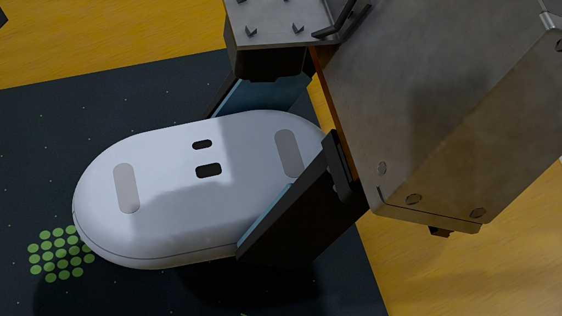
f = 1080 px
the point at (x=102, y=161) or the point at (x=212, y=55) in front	point at (x=102, y=161)
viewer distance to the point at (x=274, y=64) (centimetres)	36.1
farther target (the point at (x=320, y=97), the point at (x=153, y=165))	point at (x=320, y=97)
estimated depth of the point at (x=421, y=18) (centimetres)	32.5
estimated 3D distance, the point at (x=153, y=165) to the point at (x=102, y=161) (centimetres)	2.0
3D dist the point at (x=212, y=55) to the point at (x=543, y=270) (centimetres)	19.0
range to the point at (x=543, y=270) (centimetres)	45.2
